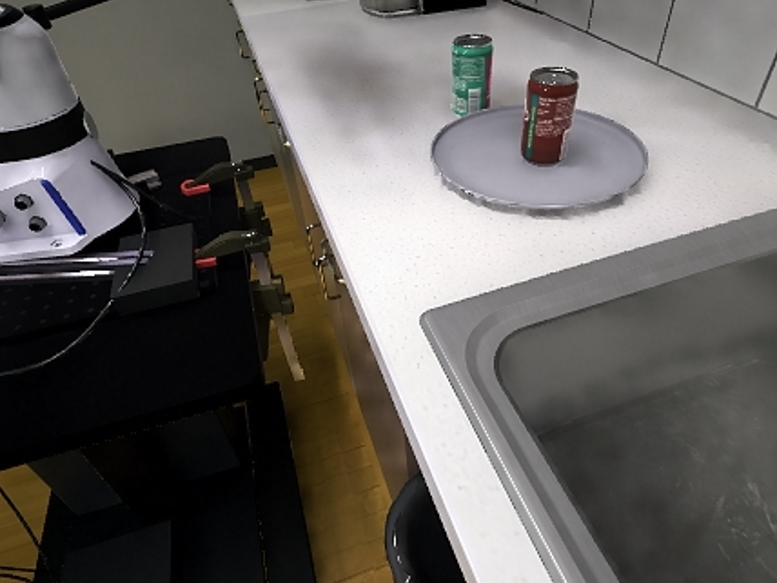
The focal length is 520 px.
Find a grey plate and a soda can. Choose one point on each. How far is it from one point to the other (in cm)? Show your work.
Grey plate: at (511, 178), depth ≈ 62.4 cm
Soda can: at (545, 93), depth ≈ 57.6 cm
Difference in the image plane ≈ 9.0 cm
Depth difference = 62.4 - 57.6 = 4.8 cm
Total distance = √(difference in the image plane² + depth difference²) = √(9.0² + 4.8²) = 10.2 cm
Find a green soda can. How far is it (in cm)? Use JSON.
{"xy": [465, 91], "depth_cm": 72.9}
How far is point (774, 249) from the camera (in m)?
0.509
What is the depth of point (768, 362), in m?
0.554
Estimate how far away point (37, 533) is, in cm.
120.6
